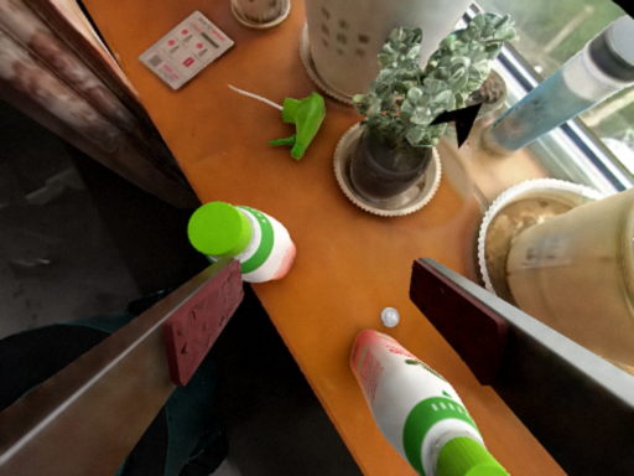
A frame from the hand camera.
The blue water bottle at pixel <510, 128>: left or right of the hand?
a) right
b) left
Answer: a
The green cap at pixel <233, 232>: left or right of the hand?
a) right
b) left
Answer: b
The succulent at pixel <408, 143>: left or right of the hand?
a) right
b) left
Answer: a
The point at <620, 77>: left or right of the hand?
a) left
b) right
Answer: b
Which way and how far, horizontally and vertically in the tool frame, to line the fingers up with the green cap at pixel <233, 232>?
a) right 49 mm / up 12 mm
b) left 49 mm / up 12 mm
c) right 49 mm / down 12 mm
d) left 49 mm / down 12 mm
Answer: b
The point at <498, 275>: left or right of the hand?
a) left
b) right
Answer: b
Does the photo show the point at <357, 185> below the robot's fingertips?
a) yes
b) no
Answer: b
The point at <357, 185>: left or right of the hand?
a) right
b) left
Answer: a
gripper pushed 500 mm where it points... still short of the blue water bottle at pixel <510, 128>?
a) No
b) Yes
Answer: a
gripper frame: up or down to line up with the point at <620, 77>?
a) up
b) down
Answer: a
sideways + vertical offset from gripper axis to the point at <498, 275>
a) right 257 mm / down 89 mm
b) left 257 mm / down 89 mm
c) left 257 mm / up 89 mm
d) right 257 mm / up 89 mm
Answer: a
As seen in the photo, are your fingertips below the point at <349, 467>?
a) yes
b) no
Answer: b
